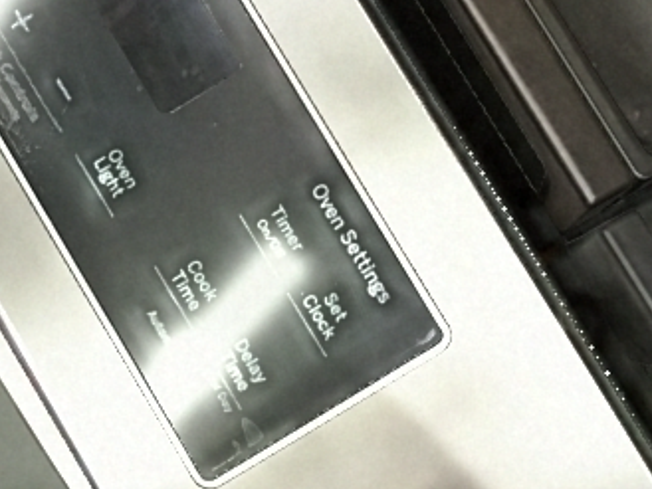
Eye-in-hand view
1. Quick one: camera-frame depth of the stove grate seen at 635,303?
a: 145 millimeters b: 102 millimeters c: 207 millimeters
c
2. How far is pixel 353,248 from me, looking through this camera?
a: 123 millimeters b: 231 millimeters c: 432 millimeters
b
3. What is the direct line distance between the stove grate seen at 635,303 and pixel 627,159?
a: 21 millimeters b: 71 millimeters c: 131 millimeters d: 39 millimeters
d
